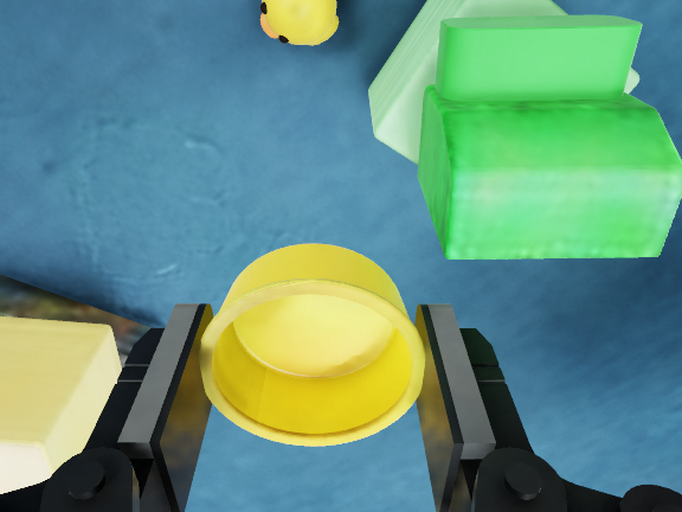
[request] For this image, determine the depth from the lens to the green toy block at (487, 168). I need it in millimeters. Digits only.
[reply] 137
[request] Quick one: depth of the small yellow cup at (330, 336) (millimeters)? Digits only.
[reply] 121
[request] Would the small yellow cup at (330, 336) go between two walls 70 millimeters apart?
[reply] Yes
